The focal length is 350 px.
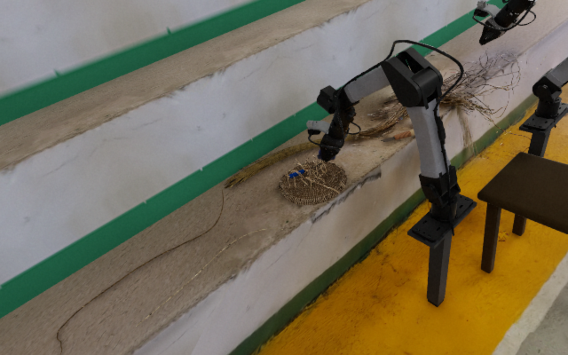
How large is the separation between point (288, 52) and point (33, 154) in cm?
91.1

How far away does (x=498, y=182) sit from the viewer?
1.108m

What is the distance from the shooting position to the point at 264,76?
1313mm

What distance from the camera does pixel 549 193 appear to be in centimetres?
103.0

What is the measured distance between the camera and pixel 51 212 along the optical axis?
1019 millimetres

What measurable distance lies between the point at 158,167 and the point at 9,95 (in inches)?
22.91

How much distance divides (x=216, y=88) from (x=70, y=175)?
0.533 m

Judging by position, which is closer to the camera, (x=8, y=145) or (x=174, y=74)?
(x=8, y=145)

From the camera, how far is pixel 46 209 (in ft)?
3.310

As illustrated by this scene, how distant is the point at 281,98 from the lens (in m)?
1.402

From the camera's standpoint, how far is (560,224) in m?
0.939

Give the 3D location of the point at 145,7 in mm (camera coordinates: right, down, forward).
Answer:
(-544, -670, 1363)

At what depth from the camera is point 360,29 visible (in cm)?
153.8

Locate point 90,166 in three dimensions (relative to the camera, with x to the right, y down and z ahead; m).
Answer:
(-0.581, -0.033, 1.042)

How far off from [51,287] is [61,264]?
80 mm

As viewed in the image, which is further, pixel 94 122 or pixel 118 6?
pixel 118 6

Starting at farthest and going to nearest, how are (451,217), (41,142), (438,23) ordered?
(438,23), (41,142), (451,217)

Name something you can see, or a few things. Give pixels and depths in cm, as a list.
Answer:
- brown chair (528,199): 102.8 cm
